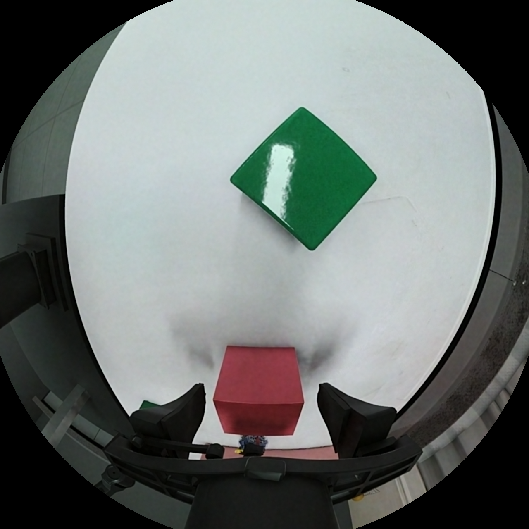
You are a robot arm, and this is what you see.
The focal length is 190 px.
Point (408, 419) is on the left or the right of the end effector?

right

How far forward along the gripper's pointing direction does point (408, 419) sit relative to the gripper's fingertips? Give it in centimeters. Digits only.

7.0

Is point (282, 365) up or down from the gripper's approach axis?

up

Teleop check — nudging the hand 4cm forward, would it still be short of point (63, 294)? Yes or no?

No.

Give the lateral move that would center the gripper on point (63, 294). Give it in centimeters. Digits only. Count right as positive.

-26.2

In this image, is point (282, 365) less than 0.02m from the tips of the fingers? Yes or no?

No.

